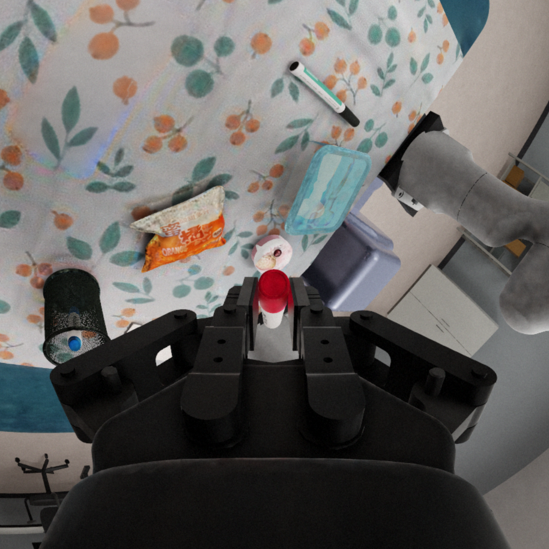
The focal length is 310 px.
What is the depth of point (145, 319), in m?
0.455
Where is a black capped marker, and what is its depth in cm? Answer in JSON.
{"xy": [323, 92], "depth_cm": 35.0}
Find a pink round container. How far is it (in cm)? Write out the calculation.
Location: (273, 256)
Edge pixels: (257, 268), (285, 240)
Apparent span = sqrt((285 - 257)^2 + (268 - 240)^2) = 40 px
True span: about 6.3 cm
Depth = focal length * true span / apparent span = 310 * 6.3 / 40 = 48.8 cm
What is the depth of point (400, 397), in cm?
8.8
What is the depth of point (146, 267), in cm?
37.4
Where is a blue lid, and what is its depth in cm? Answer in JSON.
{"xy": [327, 192], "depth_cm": 42.8}
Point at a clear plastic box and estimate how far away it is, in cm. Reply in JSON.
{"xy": [293, 183], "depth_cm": 42.0}
